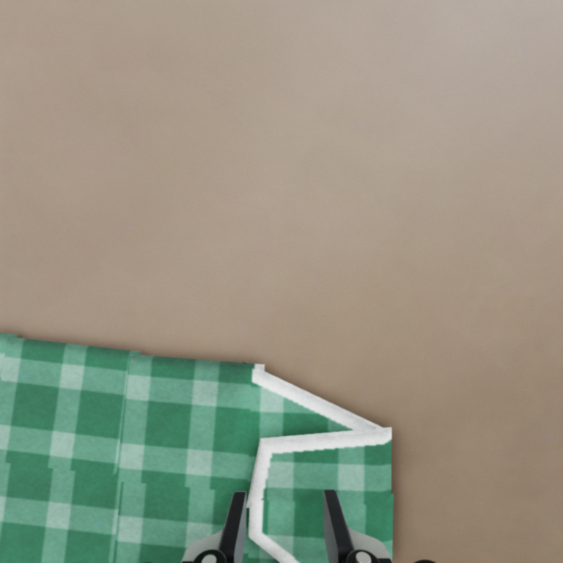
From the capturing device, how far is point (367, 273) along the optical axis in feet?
0.584

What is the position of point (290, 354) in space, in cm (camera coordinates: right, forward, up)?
(0.6, 17.7, -4.4)

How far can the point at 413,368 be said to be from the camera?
0.174 meters

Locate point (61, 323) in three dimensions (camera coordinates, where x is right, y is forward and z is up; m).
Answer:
(-0.137, 0.182, -0.026)

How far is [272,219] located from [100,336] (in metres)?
0.130

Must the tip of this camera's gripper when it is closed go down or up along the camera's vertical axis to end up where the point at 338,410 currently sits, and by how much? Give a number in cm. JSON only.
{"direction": "up", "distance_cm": 3.6}

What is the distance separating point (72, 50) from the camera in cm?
19.1

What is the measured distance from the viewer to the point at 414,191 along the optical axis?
0.590 feet

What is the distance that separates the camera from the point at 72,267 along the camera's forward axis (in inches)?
7.22

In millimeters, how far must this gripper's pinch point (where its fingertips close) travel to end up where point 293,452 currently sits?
27

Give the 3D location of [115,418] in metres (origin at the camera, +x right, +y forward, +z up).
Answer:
(-0.099, 0.173, -0.081)

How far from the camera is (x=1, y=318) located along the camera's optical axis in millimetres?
183

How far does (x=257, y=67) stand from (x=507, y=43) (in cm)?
15.8

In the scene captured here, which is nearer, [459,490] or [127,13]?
[459,490]

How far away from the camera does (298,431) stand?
0.555 feet

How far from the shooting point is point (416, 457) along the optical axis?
0.563 feet

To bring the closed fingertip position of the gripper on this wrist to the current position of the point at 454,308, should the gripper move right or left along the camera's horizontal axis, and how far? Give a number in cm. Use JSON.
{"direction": "right", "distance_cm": 10.3}

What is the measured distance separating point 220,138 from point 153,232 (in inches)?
2.86

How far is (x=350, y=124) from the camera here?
183mm

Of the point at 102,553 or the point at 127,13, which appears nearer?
the point at 102,553

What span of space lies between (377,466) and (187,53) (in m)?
0.278

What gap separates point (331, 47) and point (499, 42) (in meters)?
0.105

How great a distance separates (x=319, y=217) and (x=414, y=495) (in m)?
0.174

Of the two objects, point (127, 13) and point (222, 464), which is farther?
point (127, 13)

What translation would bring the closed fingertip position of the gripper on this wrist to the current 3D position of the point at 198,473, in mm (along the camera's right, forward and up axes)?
(-50, 28, 0)
